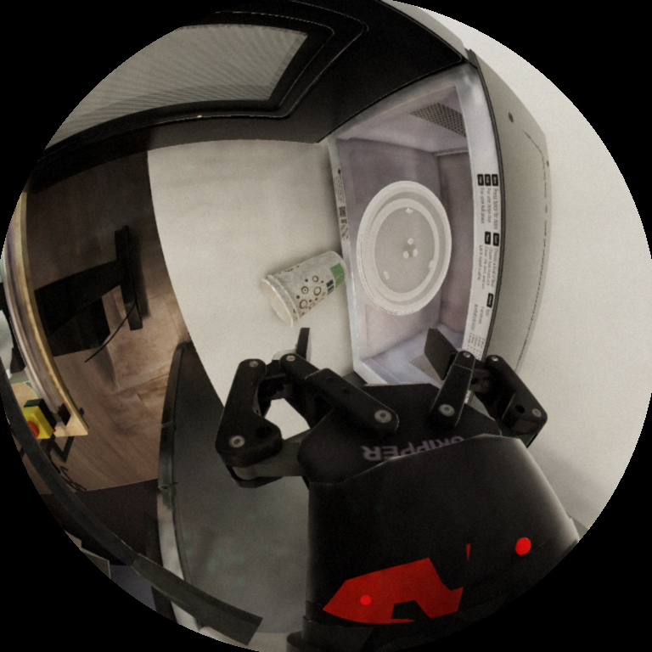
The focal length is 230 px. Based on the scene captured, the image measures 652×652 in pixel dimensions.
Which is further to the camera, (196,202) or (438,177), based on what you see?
(438,177)

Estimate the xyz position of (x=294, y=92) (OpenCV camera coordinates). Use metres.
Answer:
(-0.032, -0.235, 0.143)

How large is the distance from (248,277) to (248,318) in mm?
72

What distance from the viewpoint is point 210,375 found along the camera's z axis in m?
0.381

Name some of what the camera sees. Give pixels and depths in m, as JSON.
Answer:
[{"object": "patterned paper cup", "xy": [301, 289], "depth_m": 0.325}, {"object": "glass turntable plate", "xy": [413, 233], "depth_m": 0.394}]

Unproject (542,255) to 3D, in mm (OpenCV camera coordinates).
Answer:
(321, -105, 221)

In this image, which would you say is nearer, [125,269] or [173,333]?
[125,269]

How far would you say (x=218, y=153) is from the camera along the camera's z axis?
0.252m

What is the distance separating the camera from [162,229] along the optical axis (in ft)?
0.853

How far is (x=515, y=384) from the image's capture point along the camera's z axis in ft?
0.285

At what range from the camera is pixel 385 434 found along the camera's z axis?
0.069 metres

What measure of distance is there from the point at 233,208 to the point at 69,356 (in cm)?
151.2

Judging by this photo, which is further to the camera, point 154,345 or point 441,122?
point 154,345

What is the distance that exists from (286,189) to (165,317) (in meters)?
1.071

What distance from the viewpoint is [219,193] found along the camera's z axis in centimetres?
28.2

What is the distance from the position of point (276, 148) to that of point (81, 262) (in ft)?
4.082

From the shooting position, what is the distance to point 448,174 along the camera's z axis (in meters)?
0.377

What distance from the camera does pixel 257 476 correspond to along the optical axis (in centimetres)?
7.0
